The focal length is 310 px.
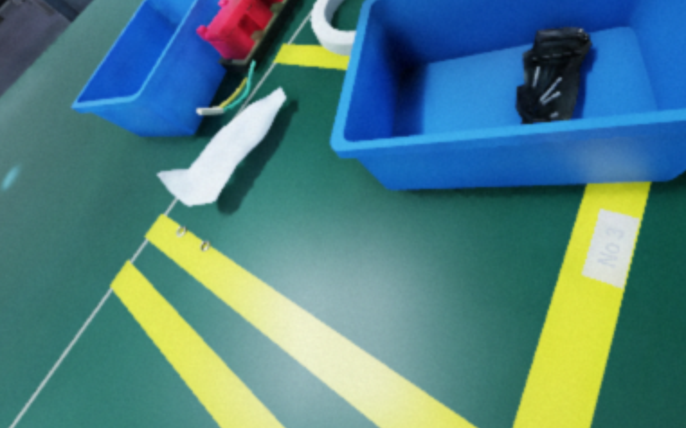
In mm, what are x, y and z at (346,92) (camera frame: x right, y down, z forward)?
(2, -58, 144)

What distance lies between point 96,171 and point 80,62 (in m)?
0.294

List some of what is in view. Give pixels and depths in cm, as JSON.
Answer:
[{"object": "white crumpled paper", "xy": [202, 191], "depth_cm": 20.6}, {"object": "blue plastic bin", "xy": [161, 69], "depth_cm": 23.4}]

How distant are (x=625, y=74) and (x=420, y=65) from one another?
0.105m

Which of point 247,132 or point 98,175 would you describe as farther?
point 98,175

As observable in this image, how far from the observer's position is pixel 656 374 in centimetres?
10.6

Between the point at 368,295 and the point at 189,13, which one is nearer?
the point at 368,295

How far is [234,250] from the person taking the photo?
0.202m

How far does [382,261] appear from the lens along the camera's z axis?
160 millimetres

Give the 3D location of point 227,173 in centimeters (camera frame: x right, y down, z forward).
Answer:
(-7.6, -2.8, 21.0)

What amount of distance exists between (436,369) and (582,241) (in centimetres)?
8.0

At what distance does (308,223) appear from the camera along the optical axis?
0.187 m

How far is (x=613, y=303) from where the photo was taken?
0.117m

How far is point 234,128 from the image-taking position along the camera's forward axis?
21.9 cm

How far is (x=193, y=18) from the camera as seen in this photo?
0.830ft

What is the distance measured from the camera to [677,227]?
117 millimetres

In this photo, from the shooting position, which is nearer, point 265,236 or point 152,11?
point 265,236

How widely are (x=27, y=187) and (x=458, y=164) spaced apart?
0.462 meters
